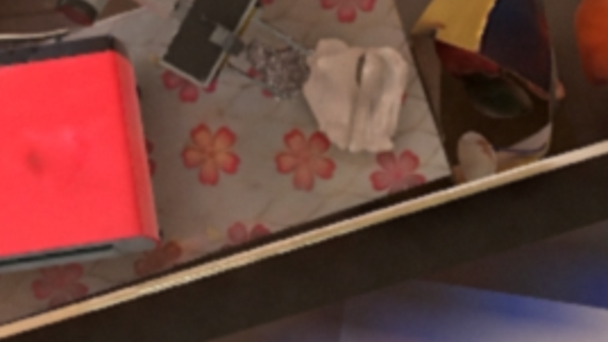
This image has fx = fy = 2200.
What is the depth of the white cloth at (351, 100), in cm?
346.0
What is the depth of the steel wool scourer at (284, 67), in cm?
320.3
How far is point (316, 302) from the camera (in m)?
4.200
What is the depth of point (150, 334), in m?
4.209
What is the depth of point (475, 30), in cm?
362.8
